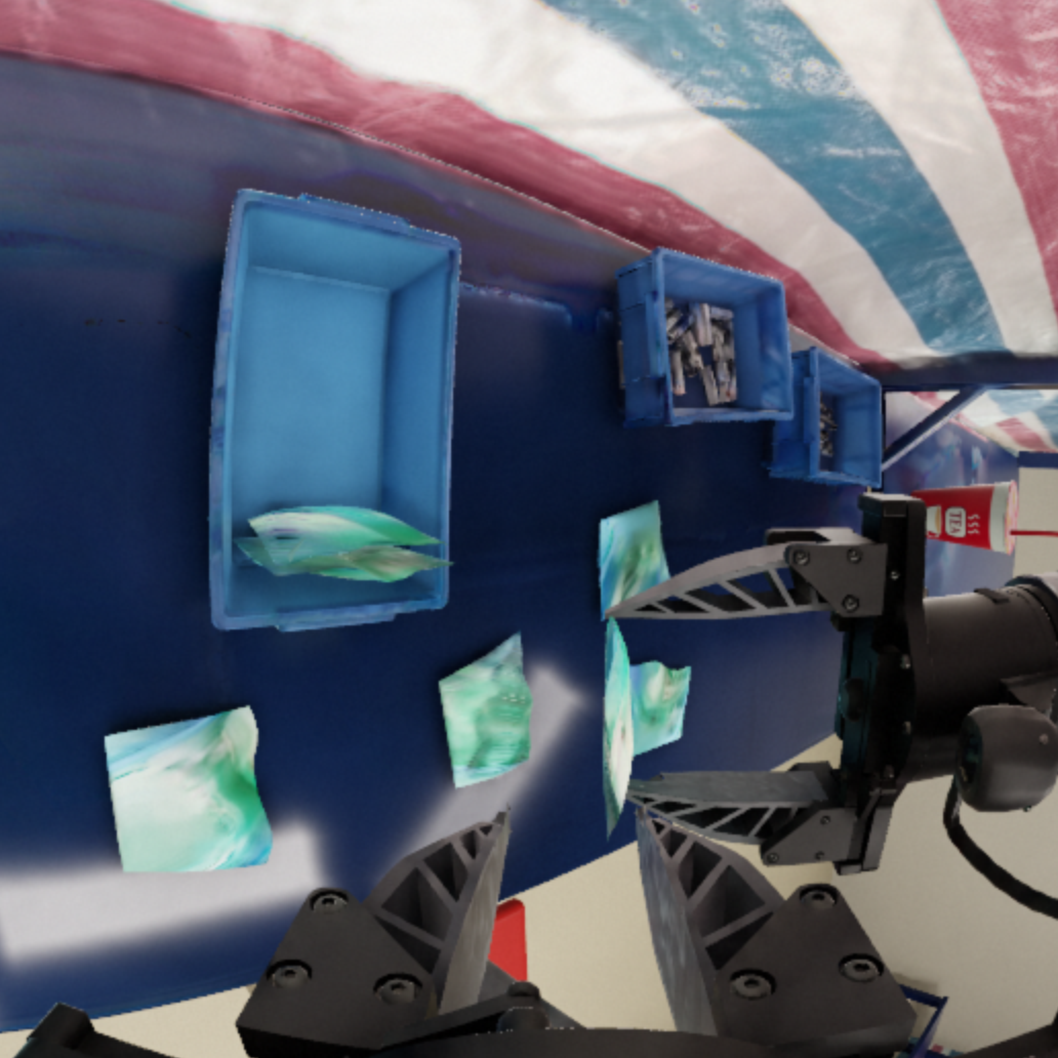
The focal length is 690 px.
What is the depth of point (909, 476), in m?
0.804
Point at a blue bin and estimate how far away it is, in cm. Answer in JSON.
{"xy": [735, 288], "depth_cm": 43.2}
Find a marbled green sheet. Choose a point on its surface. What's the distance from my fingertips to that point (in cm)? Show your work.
Where the fingertips would meet: pixel (571, 791), depth: about 15.1 cm
Marbled green sheet: pixel (614, 792), depth: about 19.5 cm
Forward = object depth - fingertip depth = 19.5 - 15.1 = 4.4 cm
Right of the fingertips: about 1.2 cm
Down from the fingertips: about 1.9 cm
Total distance = sqrt(forward^2 + right^2 + down^2) = sqrt(4.4^2 + 1.2^2 + 1.9^2) = 4.9 cm
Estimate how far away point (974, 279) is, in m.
0.475
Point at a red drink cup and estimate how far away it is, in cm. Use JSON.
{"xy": [948, 511], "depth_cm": 75.8}
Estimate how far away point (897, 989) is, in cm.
6.6
